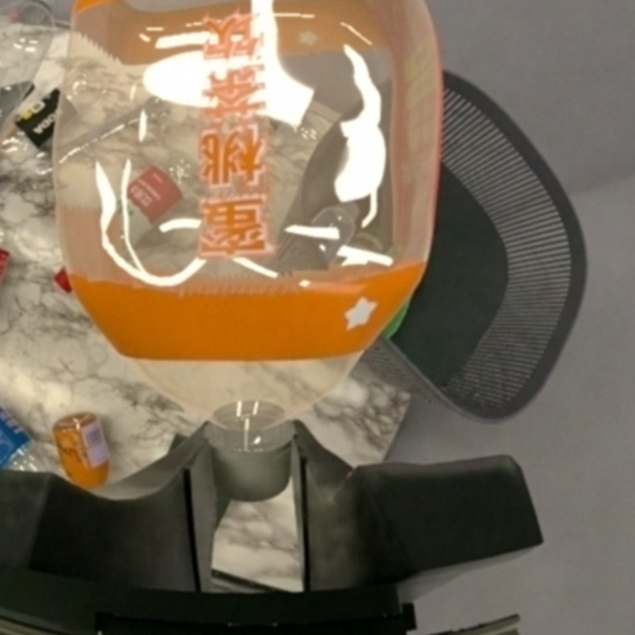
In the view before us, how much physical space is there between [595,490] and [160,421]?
50.9cm

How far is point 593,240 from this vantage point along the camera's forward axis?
0.401 metres

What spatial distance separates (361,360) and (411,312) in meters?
0.246

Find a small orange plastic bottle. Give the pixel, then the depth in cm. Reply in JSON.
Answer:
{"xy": [93, 457], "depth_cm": 36.1}

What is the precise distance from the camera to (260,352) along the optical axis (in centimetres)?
9.4

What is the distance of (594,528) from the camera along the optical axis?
23.7 cm

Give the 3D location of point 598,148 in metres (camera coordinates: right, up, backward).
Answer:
(0.373, 0.236, -0.370)

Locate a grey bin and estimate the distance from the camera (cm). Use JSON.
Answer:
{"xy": [454, 296], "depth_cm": 46.7}

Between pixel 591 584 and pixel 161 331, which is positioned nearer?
pixel 161 331

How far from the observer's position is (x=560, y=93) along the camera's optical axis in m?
0.337

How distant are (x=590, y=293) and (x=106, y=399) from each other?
0.626 metres

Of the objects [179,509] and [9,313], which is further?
[9,313]

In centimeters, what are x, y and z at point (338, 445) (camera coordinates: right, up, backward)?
(3.2, -18.2, -51.9)

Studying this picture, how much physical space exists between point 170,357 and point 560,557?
0.374 m

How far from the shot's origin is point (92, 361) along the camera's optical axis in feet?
1.385

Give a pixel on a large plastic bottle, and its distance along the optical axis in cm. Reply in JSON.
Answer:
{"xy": [264, 200], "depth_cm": 8.7}

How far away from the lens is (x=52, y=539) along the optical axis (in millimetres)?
30

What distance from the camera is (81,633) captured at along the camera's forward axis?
0.359 metres

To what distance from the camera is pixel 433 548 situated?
0.100ft

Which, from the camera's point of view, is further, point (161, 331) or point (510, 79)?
point (510, 79)
